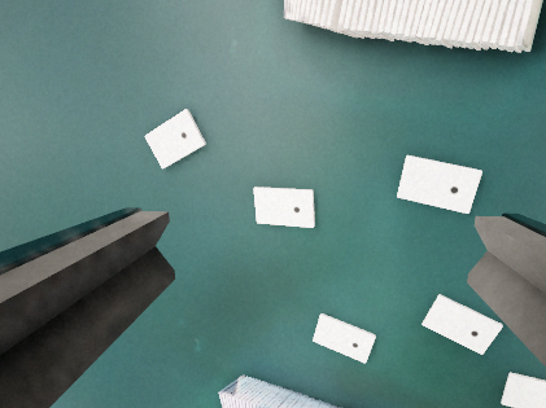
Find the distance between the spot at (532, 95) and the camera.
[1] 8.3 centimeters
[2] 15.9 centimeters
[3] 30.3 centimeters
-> 2
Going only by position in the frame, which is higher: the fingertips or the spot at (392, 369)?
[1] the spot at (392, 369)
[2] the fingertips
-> 2
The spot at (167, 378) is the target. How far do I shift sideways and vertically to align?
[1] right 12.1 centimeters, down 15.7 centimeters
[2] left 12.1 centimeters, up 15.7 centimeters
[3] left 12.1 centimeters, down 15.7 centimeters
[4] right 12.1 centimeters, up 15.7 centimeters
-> 3
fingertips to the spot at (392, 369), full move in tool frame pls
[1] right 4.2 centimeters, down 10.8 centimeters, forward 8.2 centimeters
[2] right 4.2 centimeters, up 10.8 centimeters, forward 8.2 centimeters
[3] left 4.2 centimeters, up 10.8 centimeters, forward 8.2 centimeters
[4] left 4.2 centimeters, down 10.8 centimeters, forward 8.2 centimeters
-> 1
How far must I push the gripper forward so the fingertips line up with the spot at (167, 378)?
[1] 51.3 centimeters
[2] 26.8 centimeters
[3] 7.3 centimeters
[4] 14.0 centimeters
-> 4
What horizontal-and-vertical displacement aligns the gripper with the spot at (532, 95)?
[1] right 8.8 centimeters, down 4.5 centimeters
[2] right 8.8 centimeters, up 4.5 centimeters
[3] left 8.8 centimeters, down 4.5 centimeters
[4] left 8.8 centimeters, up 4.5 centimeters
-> 2
